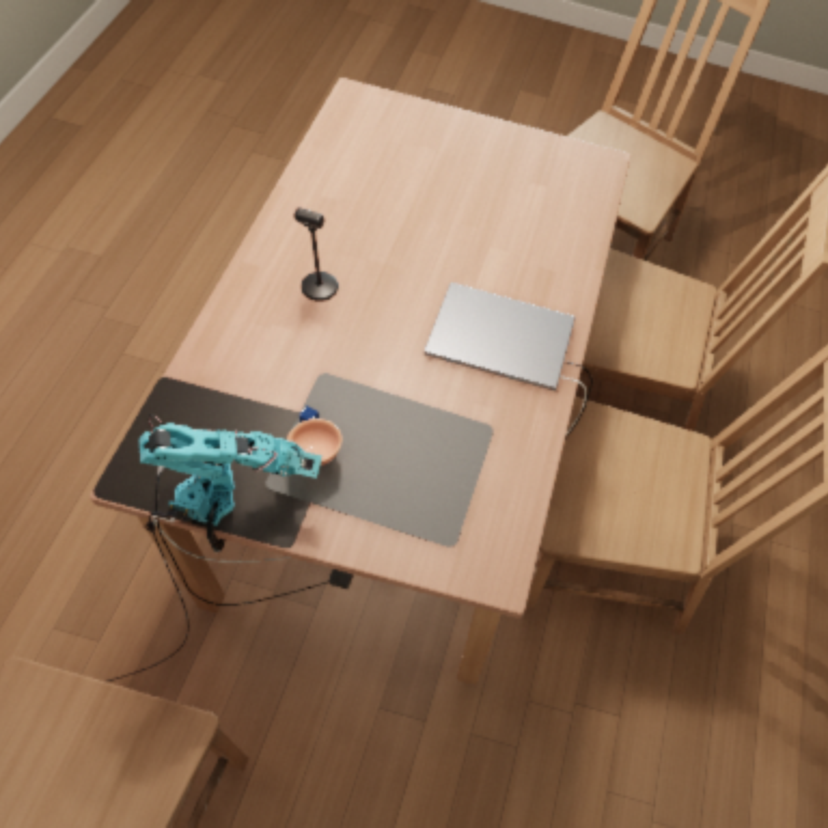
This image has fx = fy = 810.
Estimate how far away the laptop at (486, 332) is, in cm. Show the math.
True span ≈ 30.3 cm
Edge pixels: (435, 318), (564, 353)
Span in the image = √((564 − 435)² + (353 − 318)²) = 134 px
Depth = focal length × true span / span in the image = 810 × 30.3 / 134 = 183.2 cm
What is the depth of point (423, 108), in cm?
221.6
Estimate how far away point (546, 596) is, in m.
2.32
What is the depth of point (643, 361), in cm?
225.3
